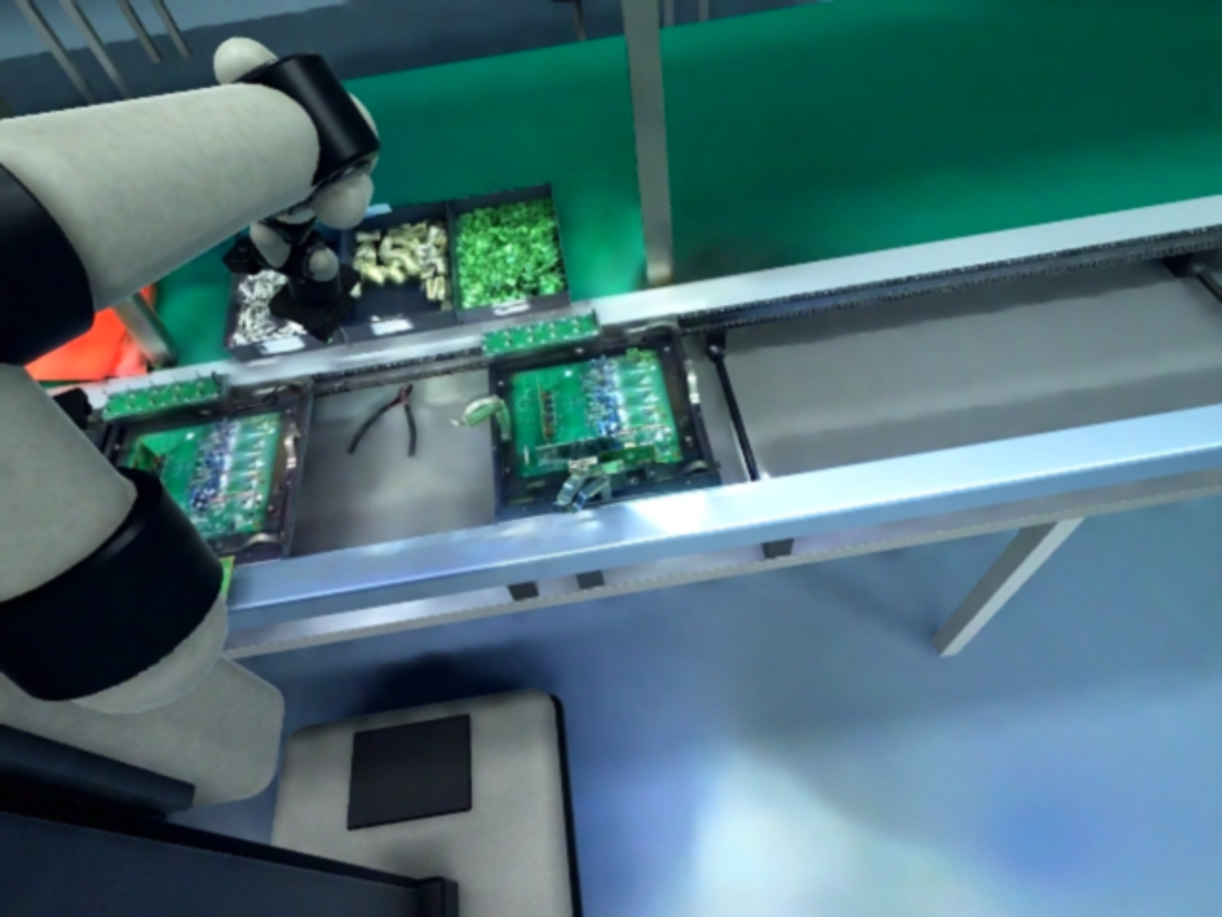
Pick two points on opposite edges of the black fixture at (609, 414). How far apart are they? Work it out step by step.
Actual size ≈ 27.0 cm
Edges: (491, 434), (698, 399)
Size in pixels = sqrt((698 - 491)^2 + (434 - 399)^2) = 210 px
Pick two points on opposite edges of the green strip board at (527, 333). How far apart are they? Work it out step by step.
Actual size ≈ 16.5 cm
Edges: (481, 341), (599, 321)
Size in pixels = sqrt((599 - 481)^2 + (341 - 321)^2) = 120 px
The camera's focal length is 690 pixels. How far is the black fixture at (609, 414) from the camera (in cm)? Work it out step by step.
Depth = focal length * actual size / size in pixels = 690 * 27.0 / 210 = 88.7 cm
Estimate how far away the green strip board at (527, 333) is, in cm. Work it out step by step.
Depth = focal length * actual size / size in pixels = 690 * 16.5 / 120 = 94.9 cm
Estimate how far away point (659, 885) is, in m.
1.190
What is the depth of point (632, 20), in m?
0.788
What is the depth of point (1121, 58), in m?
1.147
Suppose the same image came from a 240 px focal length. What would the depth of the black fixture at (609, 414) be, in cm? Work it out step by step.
Depth = focal length * actual size / size in pixels = 240 * 27.0 / 210 = 30.9 cm
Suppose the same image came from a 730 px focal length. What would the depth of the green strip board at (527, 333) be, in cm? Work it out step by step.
Depth = focal length * actual size / size in pixels = 730 * 16.5 / 120 = 100.4 cm
